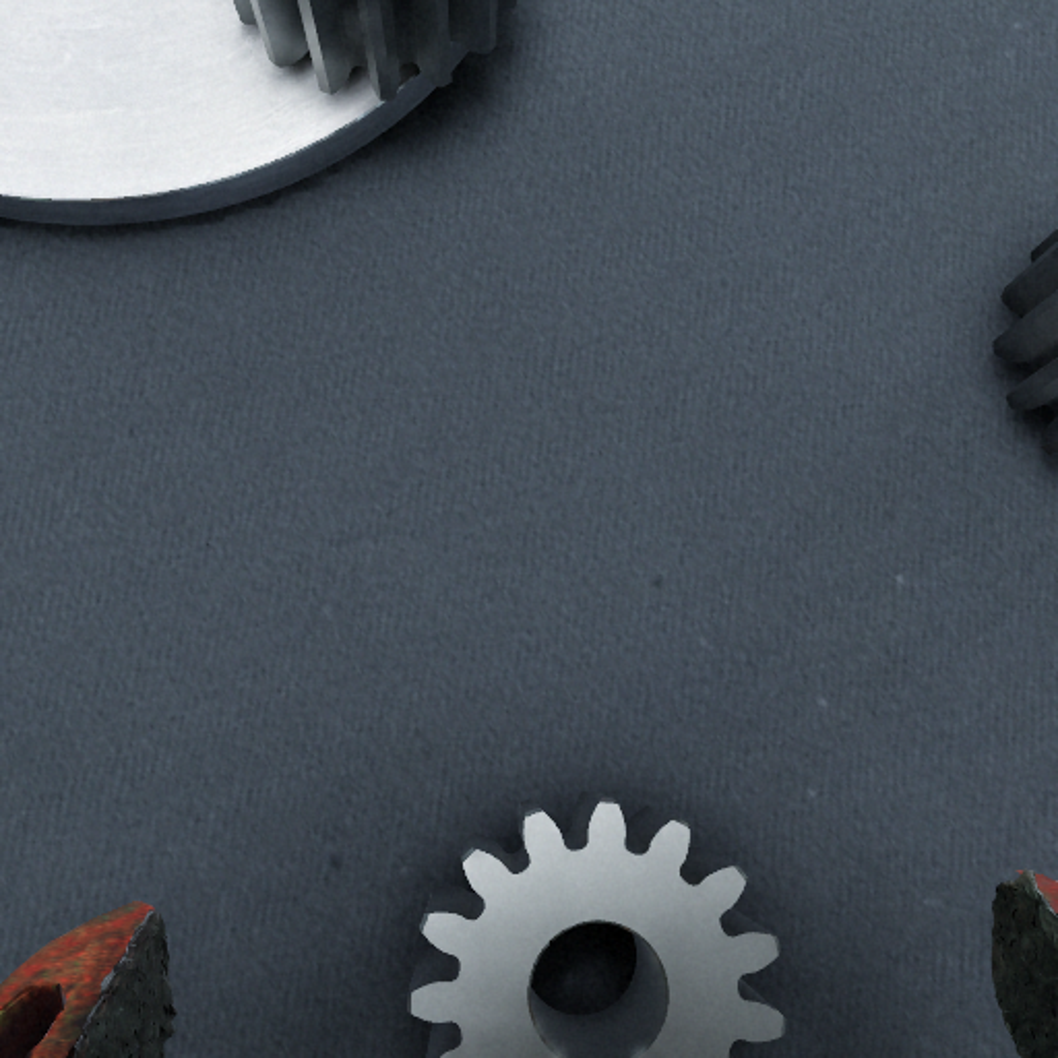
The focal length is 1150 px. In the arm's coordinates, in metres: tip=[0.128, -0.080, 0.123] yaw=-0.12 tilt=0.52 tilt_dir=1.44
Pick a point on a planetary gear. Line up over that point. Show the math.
Planetary gear: at (651, 895)
Spot straight below the gripper: (556, 928)
Gap right in the image ~ 0.011 m
Gap up in the image ~ 0.003 m
Image right, in the arm's axes = (cos(yaw), sin(yaw)) = (cos(-0.12), sin(-0.12)) = (0.993, -0.120)
Image up, in the arm's axes = (-sin(yaw), cos(yaw)) = (0.120, 0.993)
Move = gap right * image right + gap up * image up = 0.011 * (0.993, -0.120) + 0.003 * (0.120, 0.993) = (0.011, 0.002) m
Target = tip + move = (0.128, -0.080) + (0.011, 0.002) = (0.139, -0.078) m
Distance to move = sqrt(0.011**2 + 0.002**2) = 0.011 m
Already lined up (within 0.02 m)? 0.011 < 0.02, so yes
